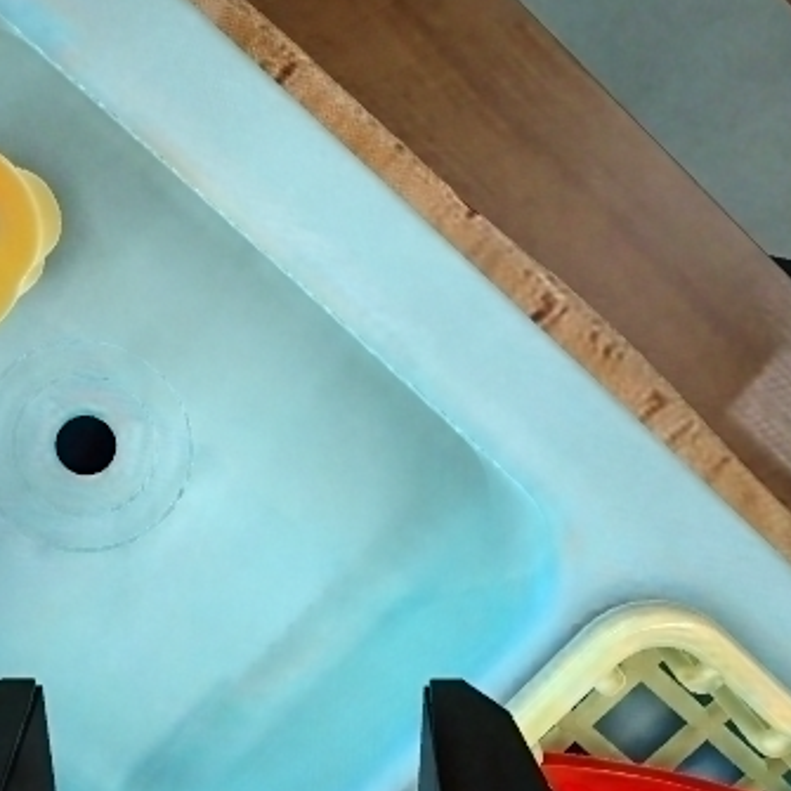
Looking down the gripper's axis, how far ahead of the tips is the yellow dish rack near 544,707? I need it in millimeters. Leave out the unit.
53

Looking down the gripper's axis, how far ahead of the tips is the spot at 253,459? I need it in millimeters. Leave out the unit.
122

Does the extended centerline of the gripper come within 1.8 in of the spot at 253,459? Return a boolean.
True

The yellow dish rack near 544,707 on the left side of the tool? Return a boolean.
False

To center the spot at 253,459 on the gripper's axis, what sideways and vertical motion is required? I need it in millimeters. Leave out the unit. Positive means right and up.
-4, -18

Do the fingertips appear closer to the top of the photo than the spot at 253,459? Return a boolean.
False

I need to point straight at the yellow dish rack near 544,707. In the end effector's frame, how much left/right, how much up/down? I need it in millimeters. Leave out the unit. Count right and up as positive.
63, -43

